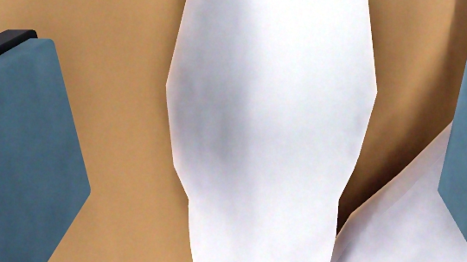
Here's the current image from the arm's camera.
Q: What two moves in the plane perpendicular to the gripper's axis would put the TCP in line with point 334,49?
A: Right by 0.012 metres / up by 0.010 metres.
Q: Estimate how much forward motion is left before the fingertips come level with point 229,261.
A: 0.007 metres.
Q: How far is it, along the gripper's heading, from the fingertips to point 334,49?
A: 0.006 metres.
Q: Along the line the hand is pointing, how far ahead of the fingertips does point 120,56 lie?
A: 0.040 metres.
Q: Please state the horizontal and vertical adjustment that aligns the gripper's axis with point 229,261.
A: Left by 0.008 metres / down by 0.039 metres.
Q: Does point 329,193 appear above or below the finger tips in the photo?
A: Below.
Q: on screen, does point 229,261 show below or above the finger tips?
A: Below.
